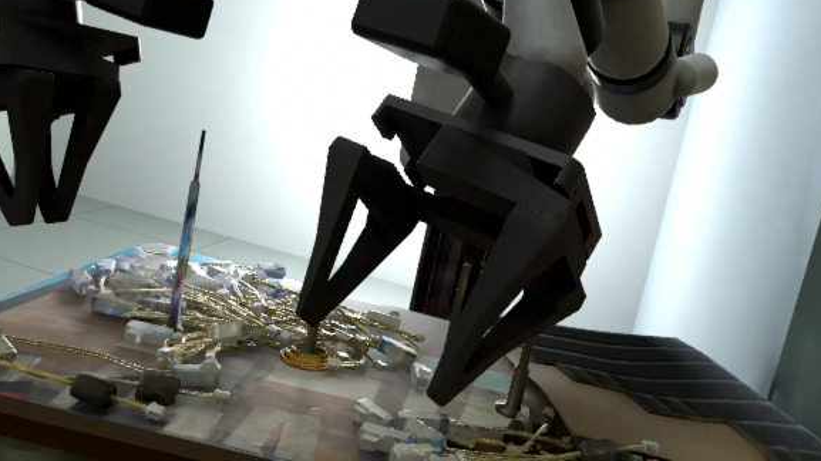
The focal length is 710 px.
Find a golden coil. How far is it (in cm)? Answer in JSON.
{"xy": [309, 359], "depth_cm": 44.8}
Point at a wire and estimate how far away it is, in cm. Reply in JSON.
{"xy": [167, 394], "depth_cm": 36.1}
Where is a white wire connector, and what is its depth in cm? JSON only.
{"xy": [83, 282], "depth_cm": 48.9}
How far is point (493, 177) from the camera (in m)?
0.28
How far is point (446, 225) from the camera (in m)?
0.34
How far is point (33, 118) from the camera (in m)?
0.35
